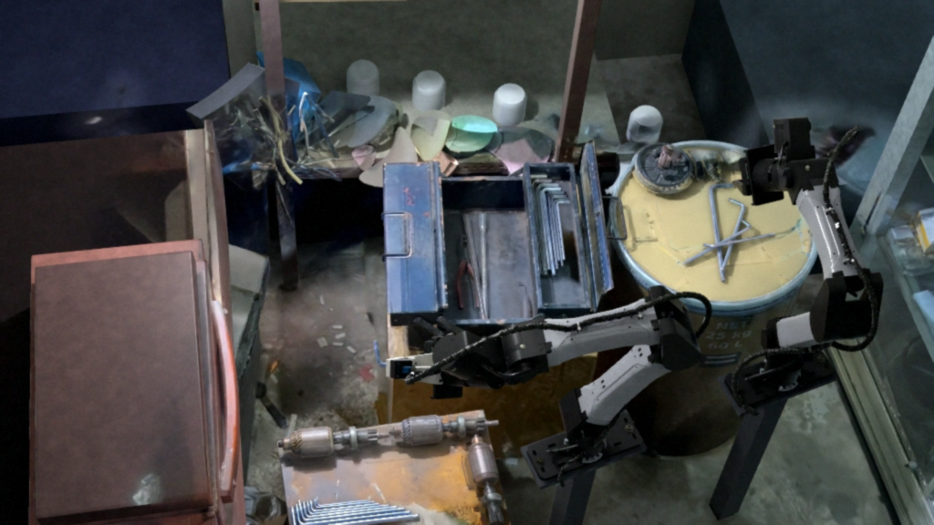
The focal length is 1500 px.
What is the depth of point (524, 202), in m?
3.133
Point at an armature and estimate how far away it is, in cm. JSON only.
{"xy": [483, 462], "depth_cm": 274.5}
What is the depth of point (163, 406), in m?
2.431
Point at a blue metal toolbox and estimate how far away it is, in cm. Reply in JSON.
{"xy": [420, 211], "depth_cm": 293.1}
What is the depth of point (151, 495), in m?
2.339
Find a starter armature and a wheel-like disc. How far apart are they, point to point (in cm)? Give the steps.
Starter armature: pixel (409, 435), depth ≈ 278.0 cm
Wheel-like disc: pixel (666, 170), depth ≈ 295.5 cm
Offset across the image ≈ 70.6 cm
Depth offset = 295.5 − 278.0 = 17.5 cm
Distance = √(offset across the image² + depth offset²) = √(70.6² + 17.5²) = 72.7 cm
